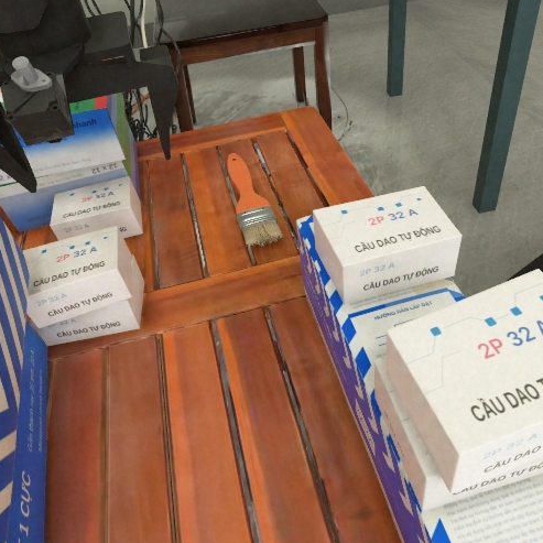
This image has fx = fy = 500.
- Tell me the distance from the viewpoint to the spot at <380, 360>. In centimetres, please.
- 23.5 centimetres
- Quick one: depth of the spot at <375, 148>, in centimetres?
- 146.6 centimetres
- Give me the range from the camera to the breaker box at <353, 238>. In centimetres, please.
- 29.3 centimetres
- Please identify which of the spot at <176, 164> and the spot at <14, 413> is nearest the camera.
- the spot at <14, 413>
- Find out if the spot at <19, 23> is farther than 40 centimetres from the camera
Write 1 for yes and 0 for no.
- 0
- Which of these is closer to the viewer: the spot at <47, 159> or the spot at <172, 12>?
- the spot at <47, 159>
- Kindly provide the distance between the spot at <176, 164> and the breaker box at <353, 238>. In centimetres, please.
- 35.4 centimetres
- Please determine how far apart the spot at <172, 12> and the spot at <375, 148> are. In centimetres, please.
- 66.6 centimetres
